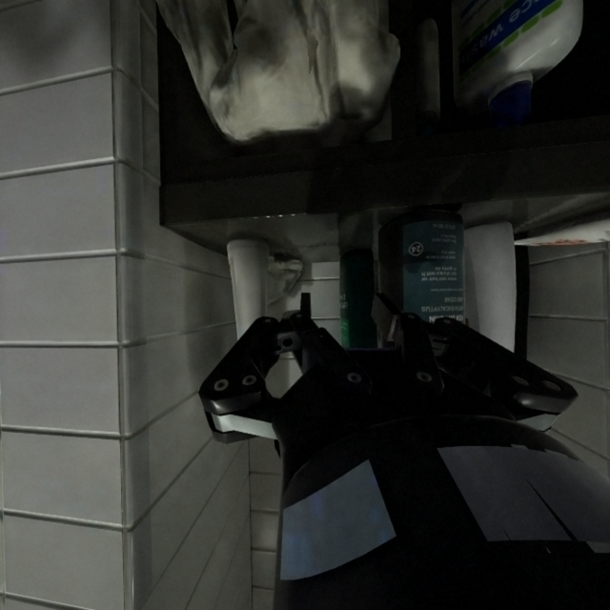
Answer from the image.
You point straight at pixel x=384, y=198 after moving 4 centimetres to the right and 8 centimetres up.
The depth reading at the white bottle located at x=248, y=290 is 22 centimetres.
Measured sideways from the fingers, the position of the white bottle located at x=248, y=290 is 9 centimetres to the left.
